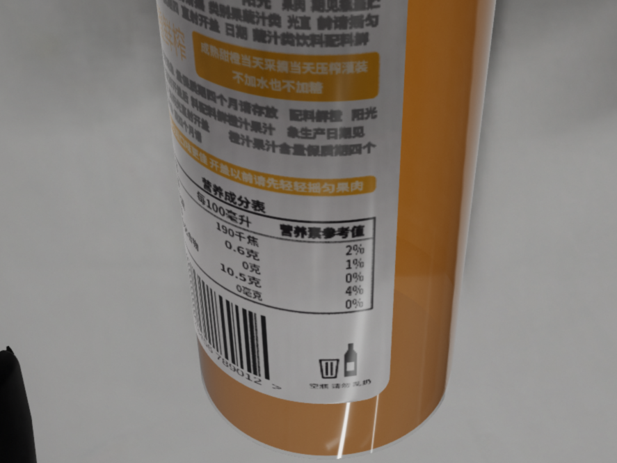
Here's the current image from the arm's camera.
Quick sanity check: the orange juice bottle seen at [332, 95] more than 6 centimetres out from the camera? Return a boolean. True
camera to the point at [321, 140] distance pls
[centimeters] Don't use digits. Thirteen centimetres.
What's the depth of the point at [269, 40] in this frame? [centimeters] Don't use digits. Twelve centimetres.
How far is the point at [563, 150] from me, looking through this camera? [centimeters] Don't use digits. Nineteen centimetres.
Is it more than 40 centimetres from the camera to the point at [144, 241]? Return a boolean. False
